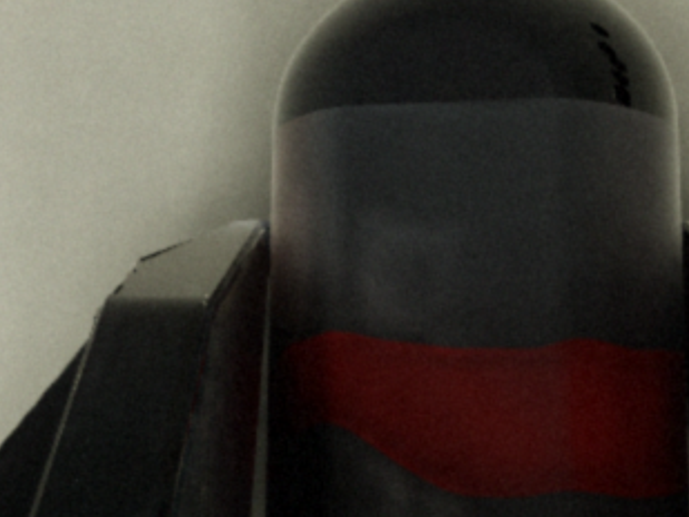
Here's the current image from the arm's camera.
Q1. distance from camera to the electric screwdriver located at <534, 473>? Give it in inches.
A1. ~3.2 inches

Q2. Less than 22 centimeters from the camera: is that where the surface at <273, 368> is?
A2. yes

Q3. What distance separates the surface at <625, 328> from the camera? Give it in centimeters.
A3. ~8.4 centimeters

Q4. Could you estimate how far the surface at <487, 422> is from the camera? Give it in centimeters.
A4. ~8.2 centimeters

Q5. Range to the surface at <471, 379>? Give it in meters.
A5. ~0.083 meters

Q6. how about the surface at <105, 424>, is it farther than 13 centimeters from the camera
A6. no

